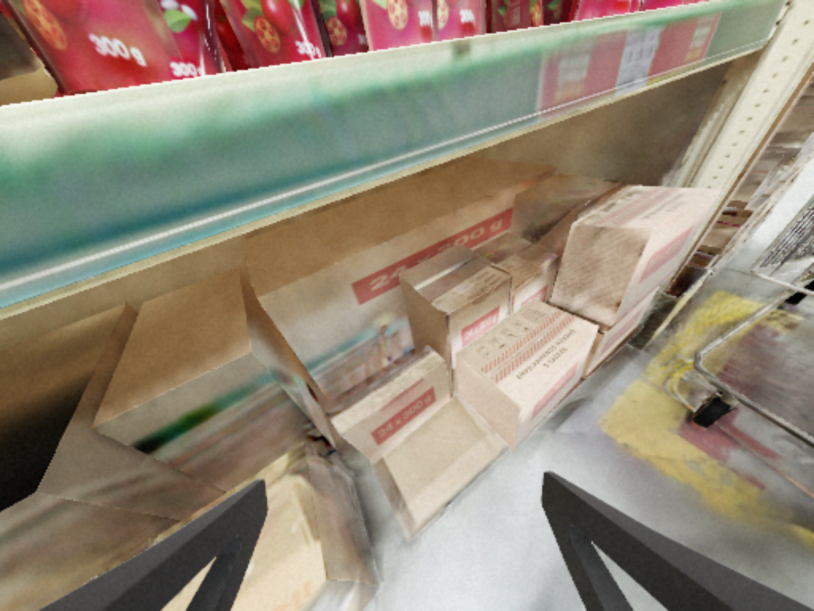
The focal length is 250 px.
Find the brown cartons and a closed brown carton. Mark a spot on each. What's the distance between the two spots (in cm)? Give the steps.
Brown cartons: pixel (307, 282), depth ≈ 57.2 cm
Closed brown carton: pixel (552, 357), depth ≈ 57.7 cm
Gap in the image plane ≈ 58.6 cm
Depth gap = 57.7 − 57.2 = 0.5 cm
Total distance = √(gap in the image plane² + depth gap²) = √(58.6² + 0.5²) = 58.6 cm
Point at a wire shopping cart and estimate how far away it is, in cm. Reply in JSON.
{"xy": [709, 408], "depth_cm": 67.9}
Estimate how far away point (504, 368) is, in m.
0.584
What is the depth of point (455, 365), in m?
0.680
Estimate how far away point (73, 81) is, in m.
0.191
